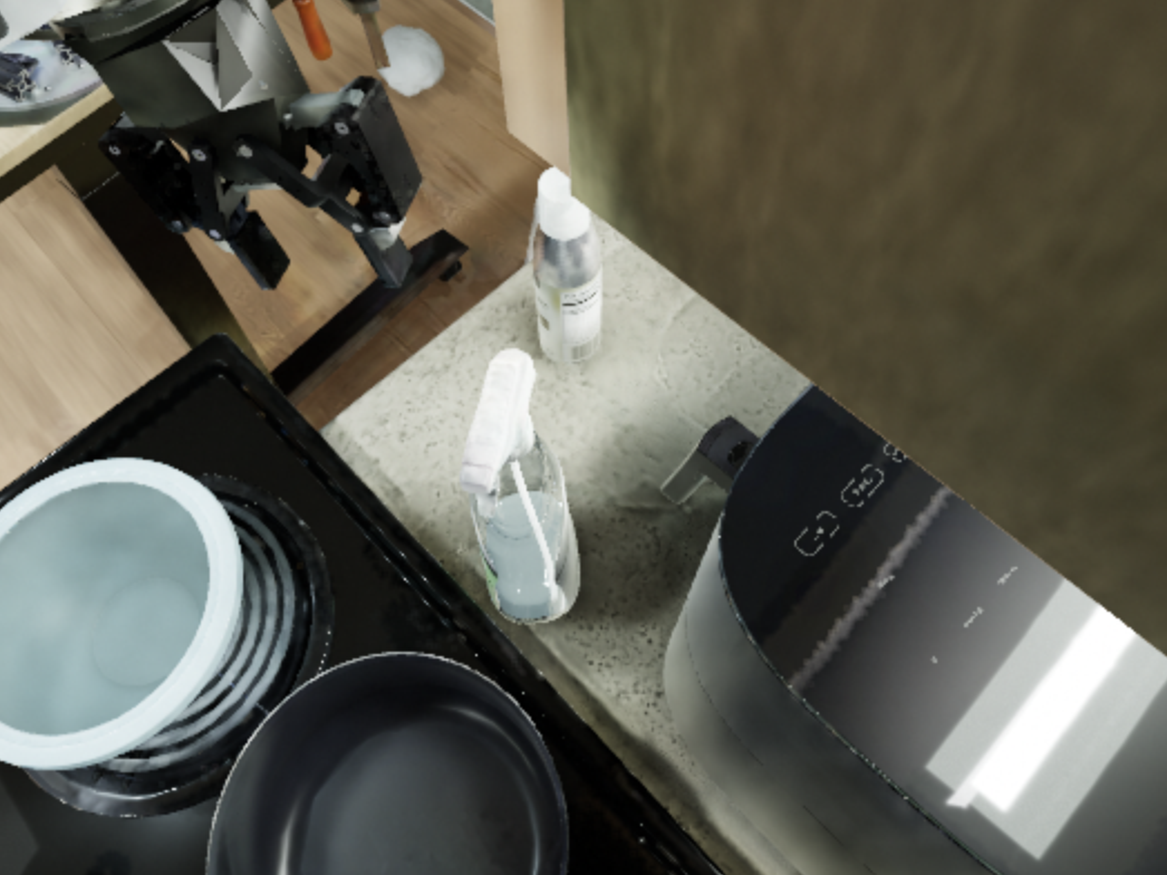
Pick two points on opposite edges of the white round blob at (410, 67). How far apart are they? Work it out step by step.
True size ~ 15.7 cm
Opposite edges: (407, 95), (416, 29)
Size in the image = sqrt((416 - 407)**2 + (95 - 29)**2) = 67 px
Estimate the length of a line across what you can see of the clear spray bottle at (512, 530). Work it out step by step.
True size ~ 6.2 cm
Opposite edges: (477, 538), (570, 519)
Size in the image = sqrt((570 - 477)**2 + (538 - 519)**2) = 95 px
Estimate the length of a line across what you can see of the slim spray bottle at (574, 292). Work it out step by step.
True size ~ 5.0 cm
Opposite edges: (535, 296), (600, 290)
Size in the image = sqrt((600 - 535)**2 + (296 - 290)**2) = 65 px
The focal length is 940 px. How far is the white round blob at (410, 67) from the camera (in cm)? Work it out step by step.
Distance = focal length * true size / size in the image = 940 * 15.7 / 67 = 220.3 cm
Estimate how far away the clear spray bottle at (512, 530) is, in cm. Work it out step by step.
Distance = focal length * true size / size in the image = 940 * 6.2 / 95 = 61.3 cm
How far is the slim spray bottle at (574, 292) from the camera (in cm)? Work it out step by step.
Distance = focal length * true size / size in the image = 940 * 5.0 / 65 = 72.3 cm
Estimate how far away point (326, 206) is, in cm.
41.4
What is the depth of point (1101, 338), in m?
0.087
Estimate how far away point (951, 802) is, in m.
0.359
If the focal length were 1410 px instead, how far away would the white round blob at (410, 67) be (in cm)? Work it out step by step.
Distance = focal length * true size / size in the image = 1410 * 15.7 / 67 = 330.4 cm
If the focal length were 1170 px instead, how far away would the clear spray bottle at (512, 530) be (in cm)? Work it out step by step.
Distance = focal length * true size / size in the image = 1170 * 6.2 / 95 = 76.4 cm
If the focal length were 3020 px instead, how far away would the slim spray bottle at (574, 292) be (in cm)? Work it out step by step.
Distance = focal length * true size / size in the image = 3020 * 5.0 / 65 = 232.3 cm
